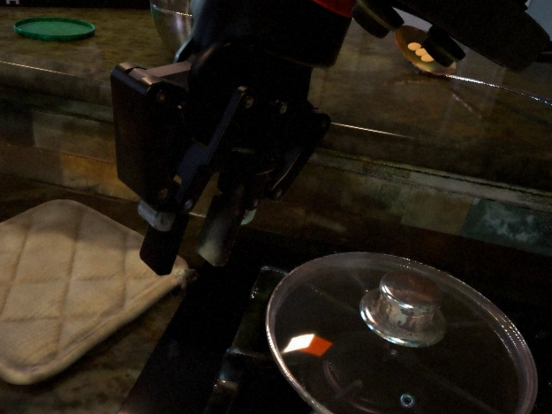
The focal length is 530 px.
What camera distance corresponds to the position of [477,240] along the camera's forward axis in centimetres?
56.2

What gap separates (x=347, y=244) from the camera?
600mm

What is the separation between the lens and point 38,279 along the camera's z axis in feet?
1.557

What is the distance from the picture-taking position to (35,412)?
14.60 inches

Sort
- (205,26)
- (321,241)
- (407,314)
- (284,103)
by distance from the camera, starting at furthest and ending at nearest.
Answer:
(321,241) → (407,314) → (284,103) → (205,26)

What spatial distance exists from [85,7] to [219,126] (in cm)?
57.7

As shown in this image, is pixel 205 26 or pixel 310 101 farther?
pixel 310 101

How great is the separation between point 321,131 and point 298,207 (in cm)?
28.3

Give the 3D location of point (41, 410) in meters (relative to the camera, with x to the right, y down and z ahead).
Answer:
(-0.169, 0.147, 0.373)

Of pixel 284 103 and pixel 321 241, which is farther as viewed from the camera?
pixel 321 241

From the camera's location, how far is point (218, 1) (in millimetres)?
224

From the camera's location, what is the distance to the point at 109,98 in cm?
50.1

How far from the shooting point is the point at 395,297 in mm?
352

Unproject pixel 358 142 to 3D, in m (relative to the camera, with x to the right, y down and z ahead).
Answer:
(0.073, -0.057, 0.474)

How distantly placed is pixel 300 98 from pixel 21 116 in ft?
1.476

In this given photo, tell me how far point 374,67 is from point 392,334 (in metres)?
0.374

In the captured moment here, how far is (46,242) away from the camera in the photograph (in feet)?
1.711
